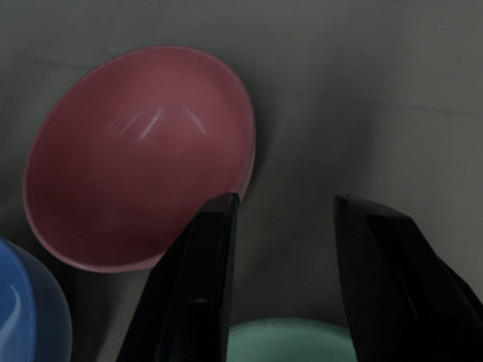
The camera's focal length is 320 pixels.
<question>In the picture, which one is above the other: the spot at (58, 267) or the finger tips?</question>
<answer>the finger tips</answer>
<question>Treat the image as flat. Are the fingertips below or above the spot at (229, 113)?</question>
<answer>below</answer>
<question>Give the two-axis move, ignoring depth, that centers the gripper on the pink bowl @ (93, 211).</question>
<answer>111 mm left / 59 mm down</answer>
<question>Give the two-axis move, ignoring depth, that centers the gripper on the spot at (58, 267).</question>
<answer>140 mm left / 100 mm down</answer>
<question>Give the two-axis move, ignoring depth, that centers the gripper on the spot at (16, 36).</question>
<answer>258 mm left / 24 mm up</answer>
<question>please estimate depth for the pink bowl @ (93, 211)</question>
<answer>206 mm</answer>
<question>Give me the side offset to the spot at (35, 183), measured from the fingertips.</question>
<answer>132 mm left</answer>
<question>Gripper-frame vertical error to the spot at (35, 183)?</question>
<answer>32 mm down</answer>
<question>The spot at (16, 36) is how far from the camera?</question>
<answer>336 mm</answer>
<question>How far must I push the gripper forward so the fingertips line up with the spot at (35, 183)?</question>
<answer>65 mm</answer>
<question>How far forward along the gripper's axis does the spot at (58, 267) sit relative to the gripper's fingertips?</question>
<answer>69 mm</answer>
